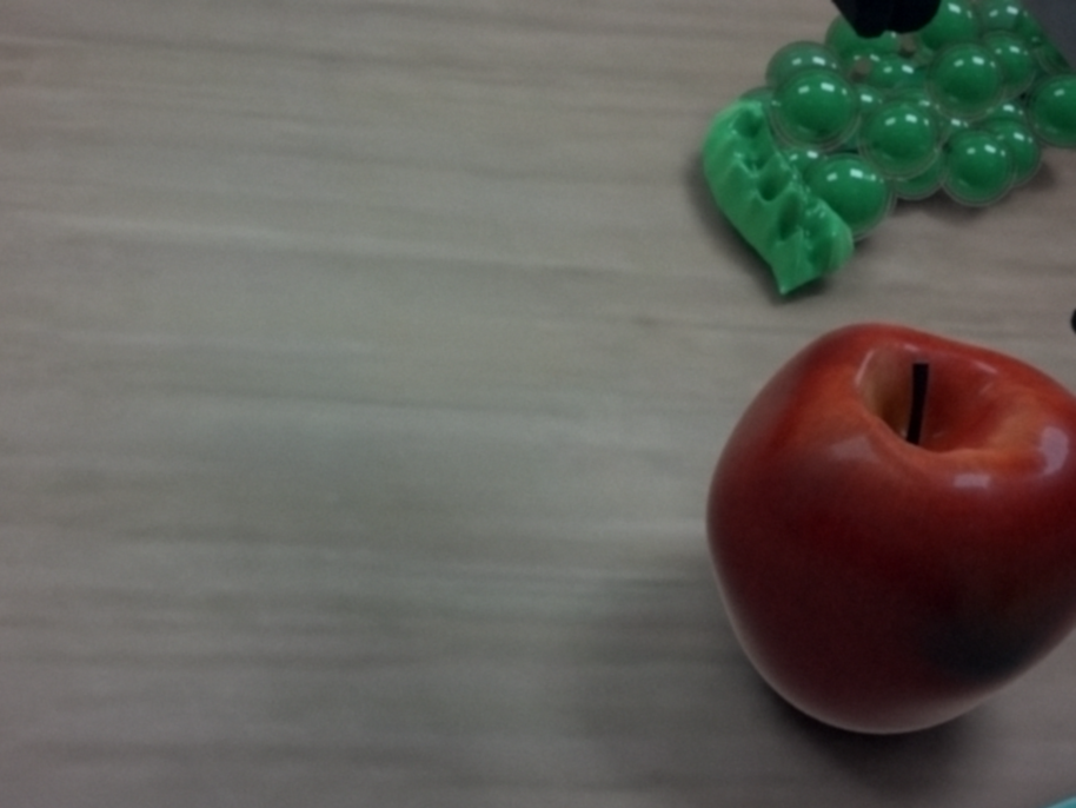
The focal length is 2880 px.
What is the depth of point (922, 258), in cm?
67.2
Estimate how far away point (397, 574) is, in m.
0.567
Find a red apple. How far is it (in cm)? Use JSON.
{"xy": [943, 523], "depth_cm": 50.4}
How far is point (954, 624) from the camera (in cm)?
50.8
